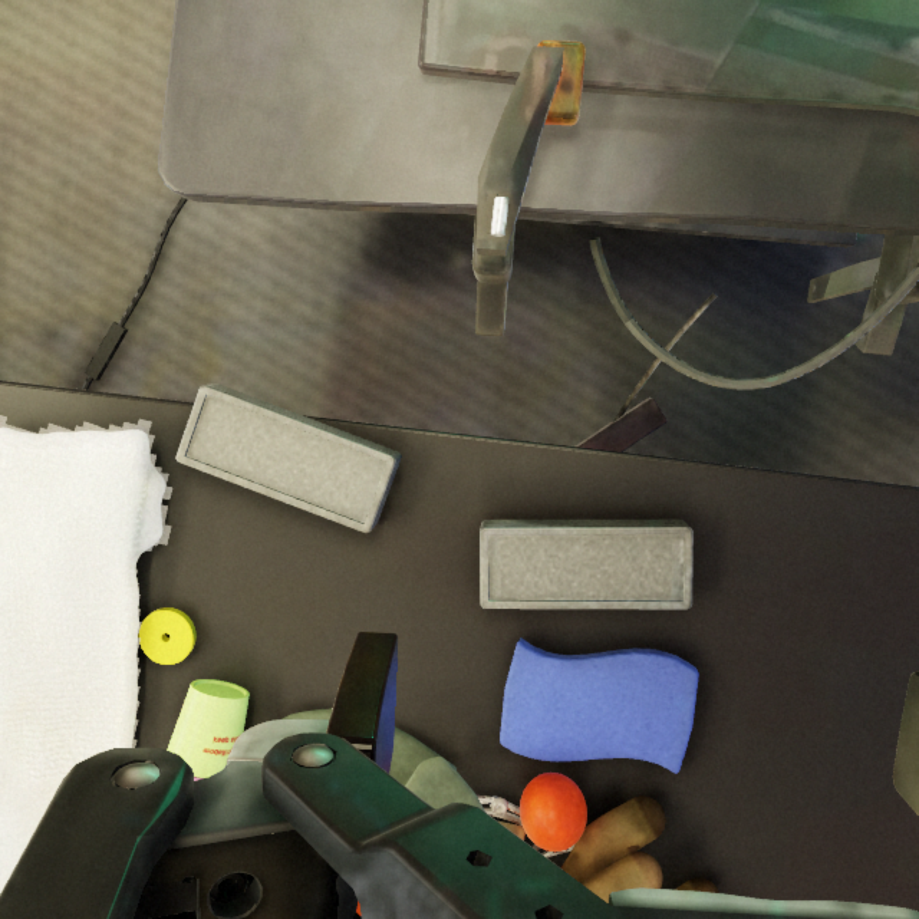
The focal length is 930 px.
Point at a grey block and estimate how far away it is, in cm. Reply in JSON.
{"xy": [534, 560], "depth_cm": 55.4}
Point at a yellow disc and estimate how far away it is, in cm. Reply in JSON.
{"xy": [183, 623], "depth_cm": 58.9}
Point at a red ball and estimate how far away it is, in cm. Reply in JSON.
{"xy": [560, 799], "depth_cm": 55.3}
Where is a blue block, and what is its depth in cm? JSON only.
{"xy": [659, 717], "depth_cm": 56.9}
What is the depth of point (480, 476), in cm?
57.9
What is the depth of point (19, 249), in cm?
132.1
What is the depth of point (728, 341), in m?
1.275
